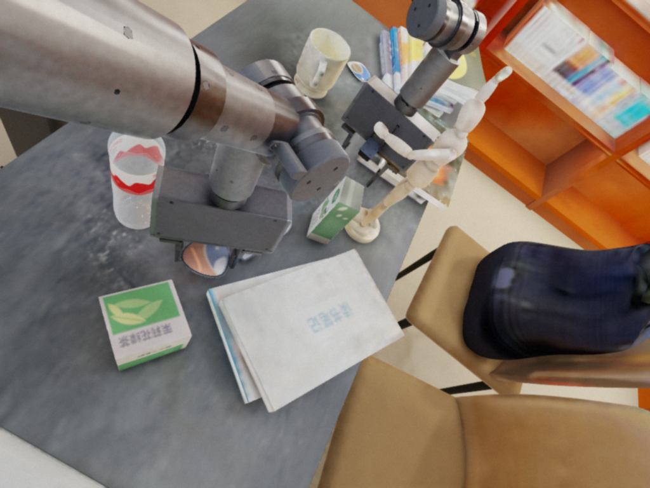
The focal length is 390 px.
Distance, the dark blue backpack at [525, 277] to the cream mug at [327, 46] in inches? approx 29.4 inches
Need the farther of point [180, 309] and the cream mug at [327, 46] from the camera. The cream mug at [327, 46] is further.
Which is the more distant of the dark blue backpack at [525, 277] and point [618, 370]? The dark blue backpack at [525, 277] is the farther one.
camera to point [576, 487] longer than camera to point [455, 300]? nope
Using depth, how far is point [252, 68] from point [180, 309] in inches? They're about 12.2 inches apart.
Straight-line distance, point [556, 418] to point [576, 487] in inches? Roughly 4.8 inches in a straight line.
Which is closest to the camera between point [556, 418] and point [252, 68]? The closer one is point [252, 68].
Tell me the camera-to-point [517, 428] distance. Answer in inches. Around 34.1 inches.
